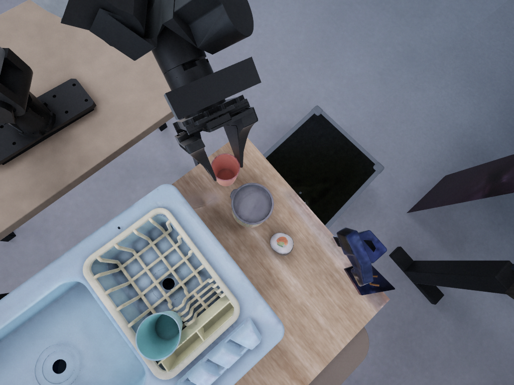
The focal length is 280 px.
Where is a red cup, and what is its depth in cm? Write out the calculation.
Location: (222, 168)
Edge pixels: (221, 153), (232, 183)
Size in the image = √((232 − 221)² + (183 − 153)²) = 32 px
Physical size ≈ 5.2 cm
Depth = focal length × physical size ÷ size in the image = 280 × 5.2 ÷ 32 = 45.5 cm
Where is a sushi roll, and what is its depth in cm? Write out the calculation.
Location: (280, 239)
Edge pixels: (270, 244), (293, 244)
Size in the image = 293 − 270 = 23 px
Physical size ≈ 3.8 cm
Depth = focal length × physical size ÷ size in the image = 280 × 3.8 ÷ 23 = 46.3 cm
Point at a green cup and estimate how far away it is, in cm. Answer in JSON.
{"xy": [161, 329], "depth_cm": 38.8}
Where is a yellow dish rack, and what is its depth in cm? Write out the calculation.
Location: (206, 330)
Edge pixels: (119, 234), (204, 349)
Size in the image = √((204 − 119)² + (349 − 234)²) = 143 px
Physical size ≈ 18.5 cm
Depth = focal length × physical size ÷ size in the image = 280 × 18.5 ÷ 143 = 36.2 cm
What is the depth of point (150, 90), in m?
0.559
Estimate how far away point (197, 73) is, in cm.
32.4
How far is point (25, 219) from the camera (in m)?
0.492
